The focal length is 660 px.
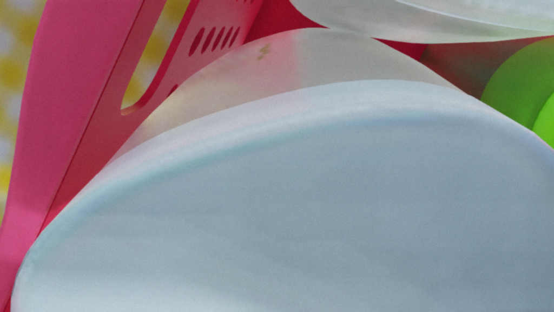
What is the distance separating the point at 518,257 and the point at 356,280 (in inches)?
0.60

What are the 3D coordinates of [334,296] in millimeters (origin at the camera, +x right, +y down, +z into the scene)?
(5, 13, 63)

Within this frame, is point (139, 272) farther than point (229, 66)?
No

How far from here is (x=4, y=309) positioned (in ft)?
0.39

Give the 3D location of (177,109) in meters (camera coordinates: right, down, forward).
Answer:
(-0.014, -0.006, 0.090)

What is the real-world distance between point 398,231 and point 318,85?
19 millimetres

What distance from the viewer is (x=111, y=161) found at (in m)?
0.08

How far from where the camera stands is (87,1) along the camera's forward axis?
0.10 m

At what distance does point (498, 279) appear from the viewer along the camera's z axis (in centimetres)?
6.2

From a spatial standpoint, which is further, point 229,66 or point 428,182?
point 229,66

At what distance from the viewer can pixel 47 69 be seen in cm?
10.6

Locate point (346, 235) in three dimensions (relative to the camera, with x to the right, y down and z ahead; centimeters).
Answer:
(0.7, 0.7, 6.2)

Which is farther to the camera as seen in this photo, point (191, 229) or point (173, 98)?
point (173, 98)

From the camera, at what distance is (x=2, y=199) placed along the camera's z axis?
0.865 ft

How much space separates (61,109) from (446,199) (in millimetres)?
70

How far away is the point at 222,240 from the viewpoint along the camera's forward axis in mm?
62

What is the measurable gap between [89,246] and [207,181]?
0.043 feet

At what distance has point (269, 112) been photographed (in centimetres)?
6.3

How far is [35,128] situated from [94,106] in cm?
1.0

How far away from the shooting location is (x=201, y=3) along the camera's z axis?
145 millimetres
